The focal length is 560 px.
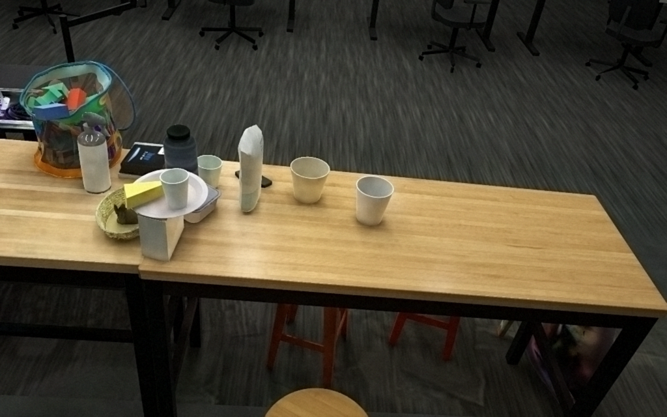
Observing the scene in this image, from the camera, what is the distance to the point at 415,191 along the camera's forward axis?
6.643 feet

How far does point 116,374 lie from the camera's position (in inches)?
95.25

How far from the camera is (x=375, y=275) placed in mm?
1645

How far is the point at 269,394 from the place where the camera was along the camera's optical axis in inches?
95.21

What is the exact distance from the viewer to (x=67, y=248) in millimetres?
1582

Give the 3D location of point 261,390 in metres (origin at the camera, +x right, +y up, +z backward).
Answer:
(-0.314, -0.795, -2.430)

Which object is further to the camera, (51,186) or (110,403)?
(110,403)

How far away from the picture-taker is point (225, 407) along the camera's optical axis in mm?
2347

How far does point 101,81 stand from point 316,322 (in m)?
1.496

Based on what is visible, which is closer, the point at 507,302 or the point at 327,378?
the point at 507,302

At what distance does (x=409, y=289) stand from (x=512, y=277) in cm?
34.6

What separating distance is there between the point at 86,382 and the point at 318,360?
3.294 ft

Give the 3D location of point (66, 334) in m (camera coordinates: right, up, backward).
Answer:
(-1.032, -0.488, -2.154)

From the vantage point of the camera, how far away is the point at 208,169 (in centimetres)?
182.5

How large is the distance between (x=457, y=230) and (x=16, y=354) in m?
1.982

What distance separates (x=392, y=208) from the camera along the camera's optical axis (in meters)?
1.927

